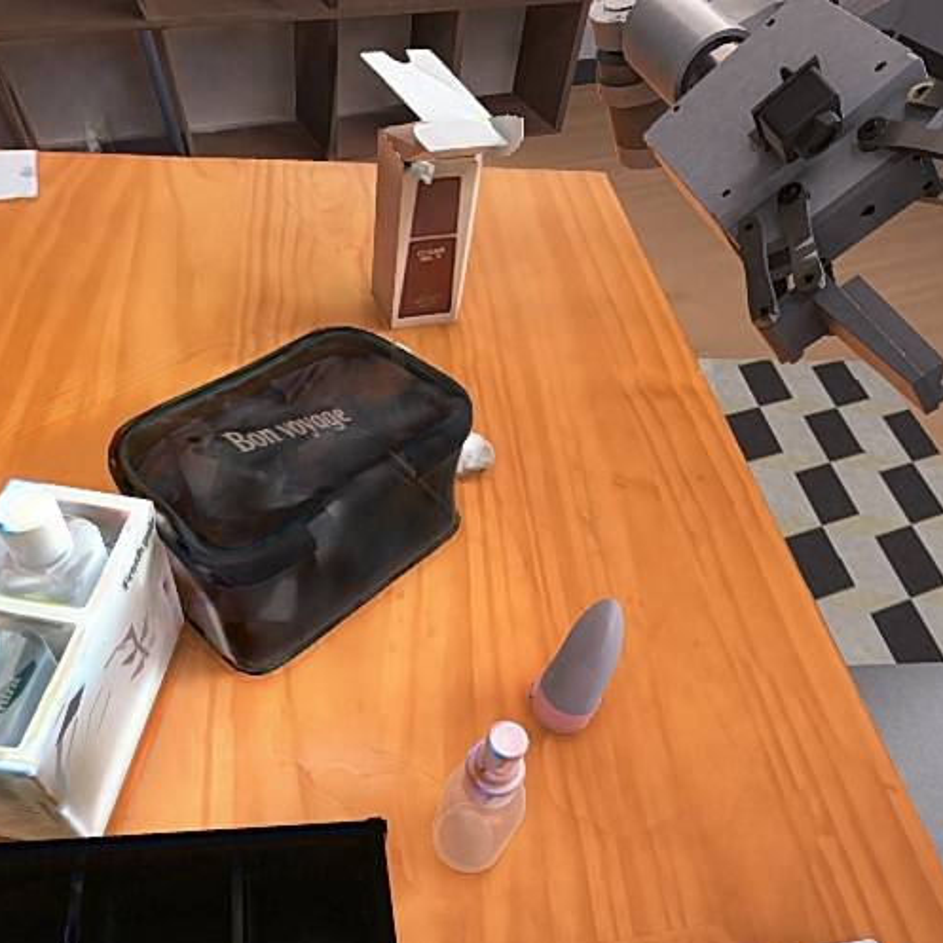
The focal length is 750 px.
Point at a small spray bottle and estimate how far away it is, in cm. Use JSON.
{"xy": [477, 843], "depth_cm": 29.6}
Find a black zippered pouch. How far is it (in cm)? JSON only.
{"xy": [258, 494], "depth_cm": 34.2}
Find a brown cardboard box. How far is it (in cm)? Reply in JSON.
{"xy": [427, 249], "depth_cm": 52.4}
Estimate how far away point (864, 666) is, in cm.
80.4
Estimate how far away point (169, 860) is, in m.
0.147
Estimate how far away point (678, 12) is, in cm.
40.8
